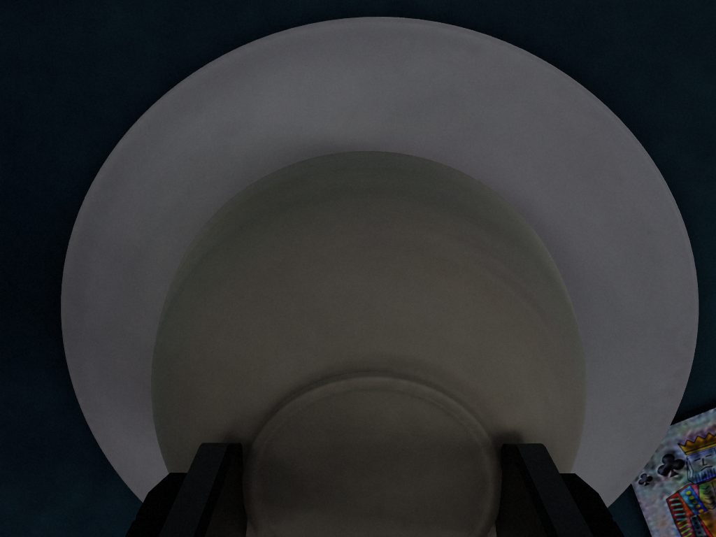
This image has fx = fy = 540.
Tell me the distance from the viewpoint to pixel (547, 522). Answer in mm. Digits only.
80
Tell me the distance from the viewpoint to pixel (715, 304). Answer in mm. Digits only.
189
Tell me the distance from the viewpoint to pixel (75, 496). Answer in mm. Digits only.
214
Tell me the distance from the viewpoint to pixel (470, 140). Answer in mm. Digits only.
162
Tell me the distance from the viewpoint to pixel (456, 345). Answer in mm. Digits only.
99
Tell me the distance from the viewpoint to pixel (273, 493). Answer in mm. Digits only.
103
